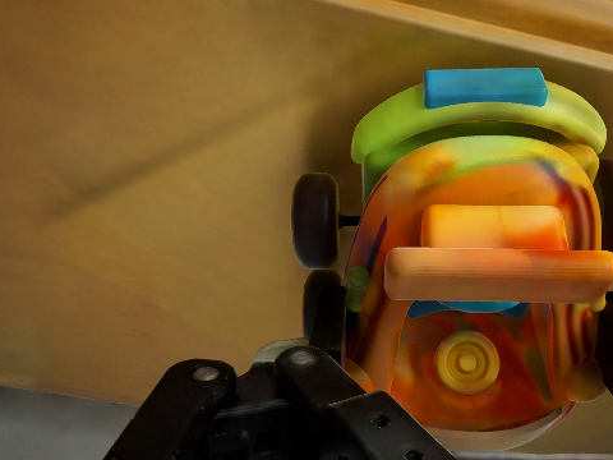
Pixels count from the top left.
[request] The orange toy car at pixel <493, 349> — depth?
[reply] 0.161 m
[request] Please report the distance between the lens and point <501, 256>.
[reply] 0.116 m
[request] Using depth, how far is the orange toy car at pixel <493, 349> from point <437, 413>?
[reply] 0.023 m
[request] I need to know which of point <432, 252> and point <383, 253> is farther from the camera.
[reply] point <383, 253>
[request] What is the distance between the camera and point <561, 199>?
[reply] 0.128 m
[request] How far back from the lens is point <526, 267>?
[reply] 0.115 m
